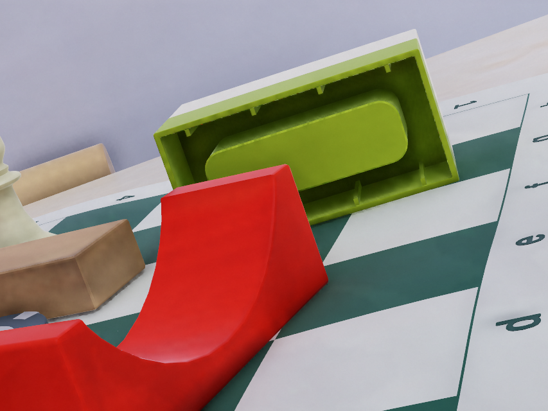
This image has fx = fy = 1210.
### Looking at this photo, what's the depth of the red block at column 212, row 296?
[a] 346 millimetres
[b] 221 millimetres
b

### Looking at this photo, what's the depth of the spot at column 373, row 354?
[a] 386 millimetres
[b] 191 millimetres
b

### Looking at this photo, what's the depth of the green box at column 372, row 101?
[a] 432 millimetres
[b] 175 millimetres
[c] 275 millimetres
c

### Looking at this photo, what's the depth of the spot at column 350, row 331?
[a] 637 millimetres
[b] 361 millimetres
[c] 204 millimetres
c

### Looking at this photo, what's the depth of the spot at column 236, row 219?
[a] 349 millimetres
[b] 532 millimetres
[c] 228 millimetres
[d] 813 millimetres
c

### Looking at this photo, what's the depth of the spot at column 229, row 17?
[a] 502 millimetres
[b] 752 millimetres
a

### The spot at column 200, row 20: more than 800 millimetres from the lens or not?
[a] Yes
[b] No
b

